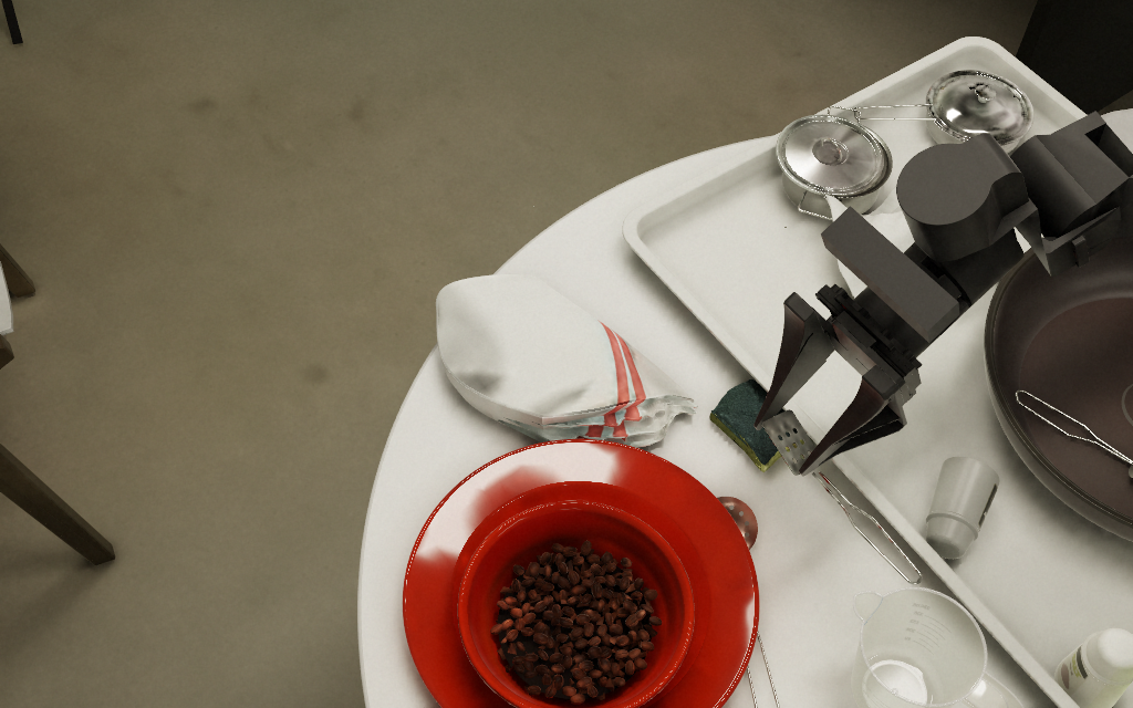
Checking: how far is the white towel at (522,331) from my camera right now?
40.8 inches

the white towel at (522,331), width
4.5 inches

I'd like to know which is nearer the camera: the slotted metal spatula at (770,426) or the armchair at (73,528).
the slotted metal spatula

